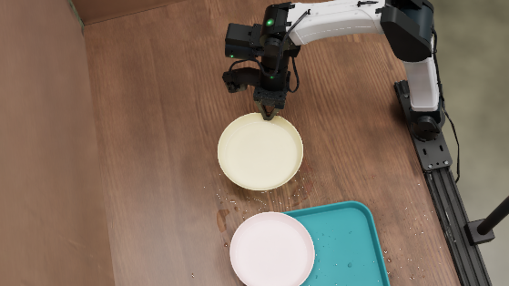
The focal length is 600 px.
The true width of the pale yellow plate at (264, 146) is 0.18 m.
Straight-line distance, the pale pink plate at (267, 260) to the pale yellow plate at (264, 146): 0.25 m.
